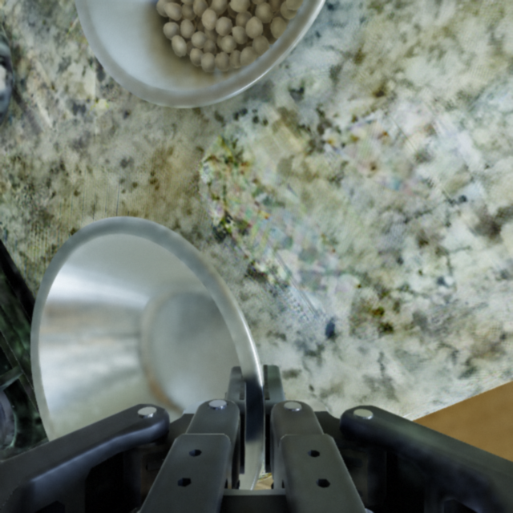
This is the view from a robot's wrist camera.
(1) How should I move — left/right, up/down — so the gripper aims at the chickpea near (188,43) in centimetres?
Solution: 3.8 to the left, 17.2 up
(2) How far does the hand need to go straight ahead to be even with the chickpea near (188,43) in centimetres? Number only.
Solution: 6.6
